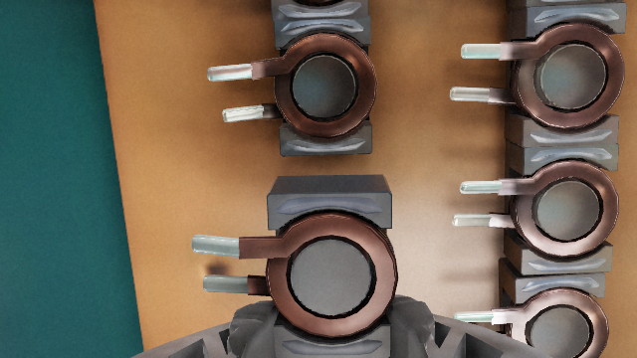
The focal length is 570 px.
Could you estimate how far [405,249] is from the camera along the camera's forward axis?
0.158 m

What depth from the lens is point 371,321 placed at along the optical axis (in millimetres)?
107

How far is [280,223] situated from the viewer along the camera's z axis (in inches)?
4.05

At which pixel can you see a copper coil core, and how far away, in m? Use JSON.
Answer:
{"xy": [551, 191], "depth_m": 0.138}

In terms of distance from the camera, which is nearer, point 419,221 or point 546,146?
point 546,146

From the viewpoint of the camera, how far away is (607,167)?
0.136 m

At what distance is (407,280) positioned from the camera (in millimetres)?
160

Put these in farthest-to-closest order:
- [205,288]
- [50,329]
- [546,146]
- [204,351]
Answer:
[50,329], [546,146], [205,288], [204,351]

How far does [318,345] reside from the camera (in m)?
0.108

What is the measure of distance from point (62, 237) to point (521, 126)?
0.447 feet

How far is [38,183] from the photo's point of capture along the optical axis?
0.170 m

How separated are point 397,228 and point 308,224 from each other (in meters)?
0.060

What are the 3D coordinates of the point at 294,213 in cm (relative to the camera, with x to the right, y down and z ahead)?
(-0.4, 0.6, 10.2)

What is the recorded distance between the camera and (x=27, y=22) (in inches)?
6.31

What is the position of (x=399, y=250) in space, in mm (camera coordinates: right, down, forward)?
(23, 20, 159)

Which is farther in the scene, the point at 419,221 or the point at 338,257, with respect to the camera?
the point at 419,221

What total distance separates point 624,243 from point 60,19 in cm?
17.0

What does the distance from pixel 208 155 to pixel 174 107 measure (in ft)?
0.051
